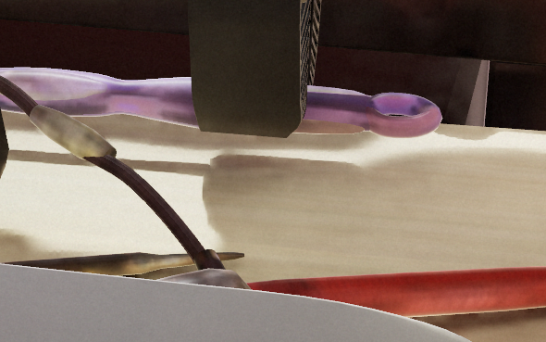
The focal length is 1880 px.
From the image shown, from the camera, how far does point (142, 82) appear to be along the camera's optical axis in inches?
19.09

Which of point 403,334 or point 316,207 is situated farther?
point 316,207

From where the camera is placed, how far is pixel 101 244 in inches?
16.49

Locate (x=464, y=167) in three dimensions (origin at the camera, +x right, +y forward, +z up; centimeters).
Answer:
(5.1, 49.8, 0.1)

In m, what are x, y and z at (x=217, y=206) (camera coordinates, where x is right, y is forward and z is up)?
(-0.013, 0.452, -0.008)

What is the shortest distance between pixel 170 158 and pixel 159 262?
0.310ft

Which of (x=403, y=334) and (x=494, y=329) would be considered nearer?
(x=403, y=334)

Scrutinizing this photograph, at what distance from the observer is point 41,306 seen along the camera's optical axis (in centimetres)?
27.3

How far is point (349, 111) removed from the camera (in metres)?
0.48

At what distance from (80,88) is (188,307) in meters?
0.21

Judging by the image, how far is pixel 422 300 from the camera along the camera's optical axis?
1.217ft

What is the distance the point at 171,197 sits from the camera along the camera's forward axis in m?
0.46

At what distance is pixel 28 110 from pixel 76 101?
0.07 m

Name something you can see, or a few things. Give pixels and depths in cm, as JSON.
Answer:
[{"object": "dark brown cable", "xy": [92, 145], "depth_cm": 40.1}]

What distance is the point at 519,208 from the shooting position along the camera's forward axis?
1.519ft

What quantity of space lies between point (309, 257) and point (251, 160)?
8.0cm

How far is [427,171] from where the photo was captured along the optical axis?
0.49 metres

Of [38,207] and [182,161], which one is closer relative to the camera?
[38,207]
